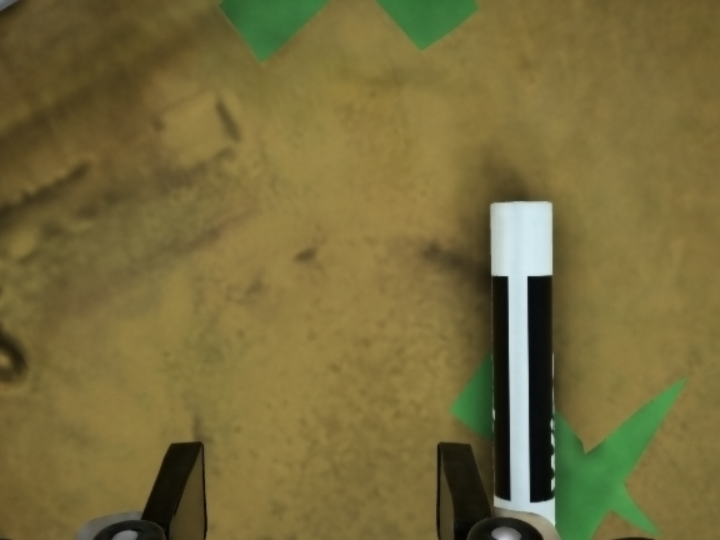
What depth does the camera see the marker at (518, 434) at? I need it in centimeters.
approximately 24.5cm
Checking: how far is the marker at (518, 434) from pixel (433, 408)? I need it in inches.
approximately 1.1in
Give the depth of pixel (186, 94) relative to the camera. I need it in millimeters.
approximately 259mm
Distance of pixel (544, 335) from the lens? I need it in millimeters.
approximately 246mm
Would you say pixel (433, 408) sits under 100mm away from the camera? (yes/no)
no
